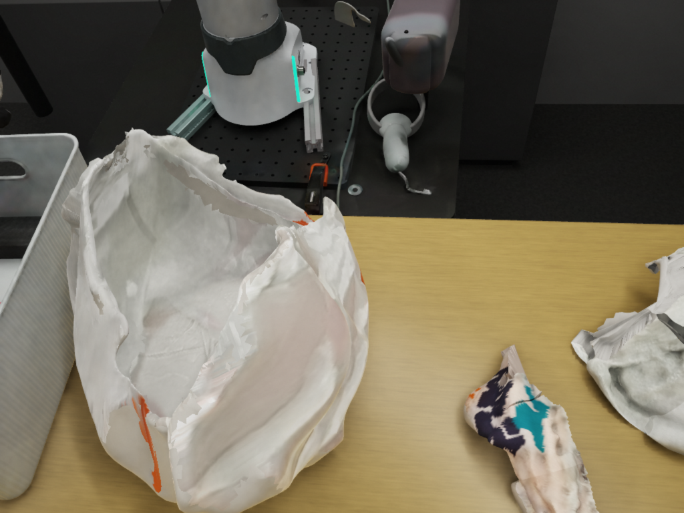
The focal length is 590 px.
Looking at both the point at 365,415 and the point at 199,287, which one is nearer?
the point at 365,415

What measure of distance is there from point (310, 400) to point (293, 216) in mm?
262

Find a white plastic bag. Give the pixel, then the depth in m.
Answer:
[238,314], 0.455 m

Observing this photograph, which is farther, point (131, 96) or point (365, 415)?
point (131, 96)

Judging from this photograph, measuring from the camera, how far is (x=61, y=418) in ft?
2.094

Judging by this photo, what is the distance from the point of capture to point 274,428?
0.464 meters

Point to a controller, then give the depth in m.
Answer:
(392, 147), 0.861 m

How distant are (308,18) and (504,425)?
0.865m

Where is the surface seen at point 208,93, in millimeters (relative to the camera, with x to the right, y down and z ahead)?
(-218, -267, 965)

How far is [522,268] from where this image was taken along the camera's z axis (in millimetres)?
715

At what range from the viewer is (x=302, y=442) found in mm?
497

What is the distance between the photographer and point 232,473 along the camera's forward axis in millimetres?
458

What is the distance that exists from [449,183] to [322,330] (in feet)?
1.459

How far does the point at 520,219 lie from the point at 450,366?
1.554 metres

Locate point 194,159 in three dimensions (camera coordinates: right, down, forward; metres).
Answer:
(-0.163, -0.106, 0.649)

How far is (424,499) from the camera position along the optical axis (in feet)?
1.830

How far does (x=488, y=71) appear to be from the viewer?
1907mm

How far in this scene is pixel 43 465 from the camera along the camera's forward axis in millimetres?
607

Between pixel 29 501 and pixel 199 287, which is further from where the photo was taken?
pixel 199 287
